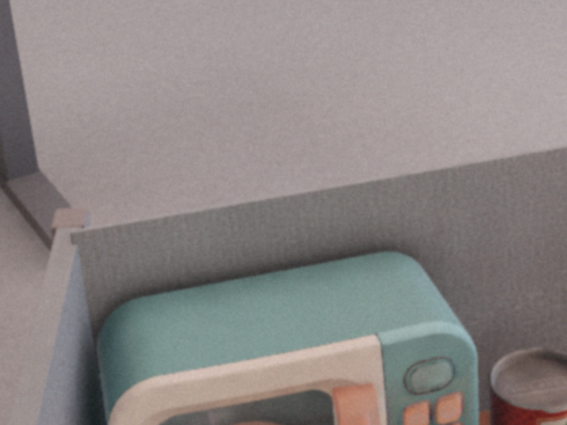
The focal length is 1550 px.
Could you estimate how far the point at column 10, row 330 is from the camera?
1: 51 in
2: 97 in
2
Could you estimate how far the point at column 19, row 290 is from the camera?
1: 101 in
2: 24 in
3: 49 in
4: 12 in
1
Could you estimate how far the point at column 203, row 202 is from the camera?
1: 30 in
2: 16 in
3: 58 in
4: 109 in
4
